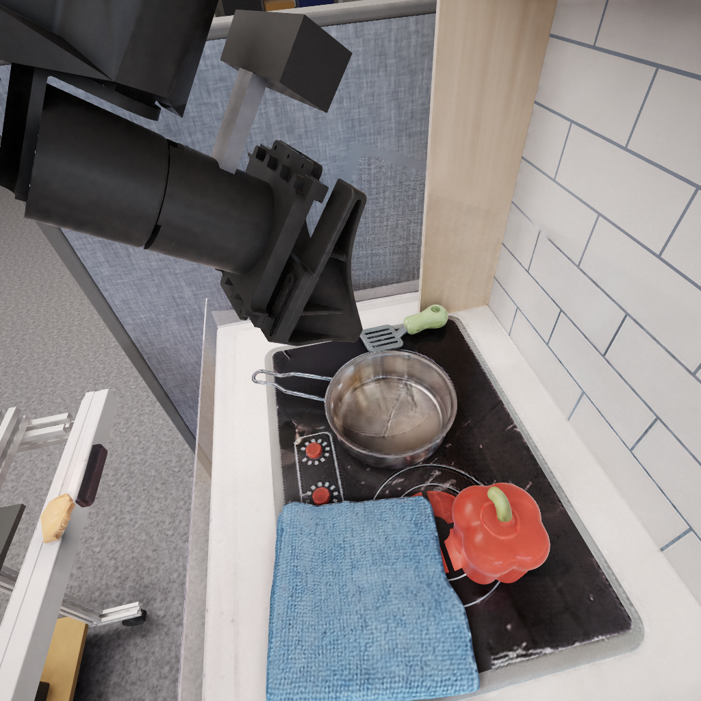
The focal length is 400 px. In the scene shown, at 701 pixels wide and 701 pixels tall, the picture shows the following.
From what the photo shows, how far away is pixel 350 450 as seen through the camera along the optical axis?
29.2 centimetres

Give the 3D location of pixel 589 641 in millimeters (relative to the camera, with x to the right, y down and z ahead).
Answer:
(128, 156, 216)

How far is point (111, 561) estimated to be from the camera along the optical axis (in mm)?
881

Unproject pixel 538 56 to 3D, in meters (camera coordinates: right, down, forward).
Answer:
(0.123, -0.192, 0.263)

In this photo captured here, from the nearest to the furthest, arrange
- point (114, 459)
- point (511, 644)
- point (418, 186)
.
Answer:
point (511, 644) < point (418, 186) < point (114, 459)

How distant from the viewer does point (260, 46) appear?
184mm

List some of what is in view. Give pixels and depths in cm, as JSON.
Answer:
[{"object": "blue towel", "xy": [406, 636], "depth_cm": 21.8}, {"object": "red pepper", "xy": [506, 513], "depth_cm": 20.0}, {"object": "silver saucepan", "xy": [372, 391], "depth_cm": 34.2}]

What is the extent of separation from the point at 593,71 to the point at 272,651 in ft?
1.203

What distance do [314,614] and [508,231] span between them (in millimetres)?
320

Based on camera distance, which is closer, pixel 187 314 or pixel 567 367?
pixel 567 367

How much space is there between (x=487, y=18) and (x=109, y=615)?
100.8 cm

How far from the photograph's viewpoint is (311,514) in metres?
0.266

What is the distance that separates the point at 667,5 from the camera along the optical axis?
0.594 feet

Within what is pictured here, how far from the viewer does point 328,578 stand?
0.787 feet

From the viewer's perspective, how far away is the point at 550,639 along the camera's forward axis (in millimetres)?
218

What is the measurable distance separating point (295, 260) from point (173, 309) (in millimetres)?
315

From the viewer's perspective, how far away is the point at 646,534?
0.255 metres

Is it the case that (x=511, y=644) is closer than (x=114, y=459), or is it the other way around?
(x=511, y=644)
